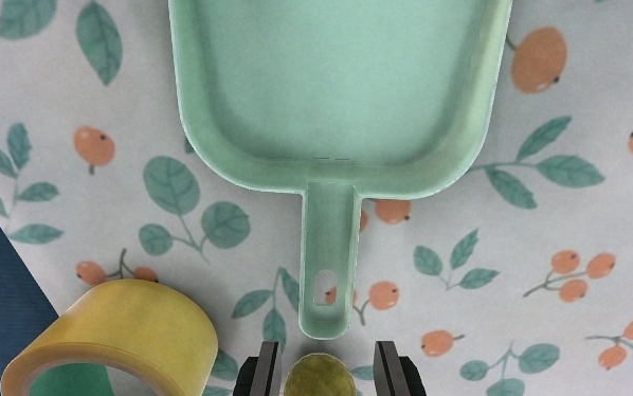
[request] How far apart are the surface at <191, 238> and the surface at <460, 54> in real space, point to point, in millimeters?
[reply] The distance from the surface at <191, 238> to the surface at <460, 54> is 177 mm.
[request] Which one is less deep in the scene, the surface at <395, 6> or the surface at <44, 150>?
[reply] Of the surface at <395, 6> and the surface at <44, 150>, nearest the camera position is the surface at <395, 6>.
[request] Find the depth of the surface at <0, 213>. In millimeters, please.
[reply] The estimated depth of the surface at <0, 213> from the camera is 168 mm.
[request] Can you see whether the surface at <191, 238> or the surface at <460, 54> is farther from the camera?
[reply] Measured from the camera, the farther of the surface at <191, 238> and the surface at <460, 54> is the surface at <191, 238>.
